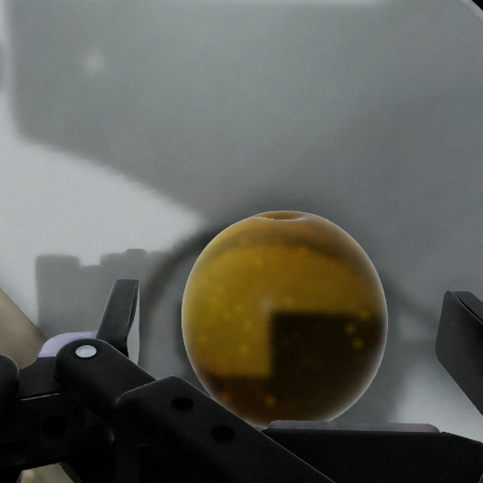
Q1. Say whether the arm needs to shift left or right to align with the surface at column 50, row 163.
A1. left

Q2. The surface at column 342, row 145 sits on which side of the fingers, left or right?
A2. right

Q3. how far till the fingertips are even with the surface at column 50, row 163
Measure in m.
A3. 0.019 m

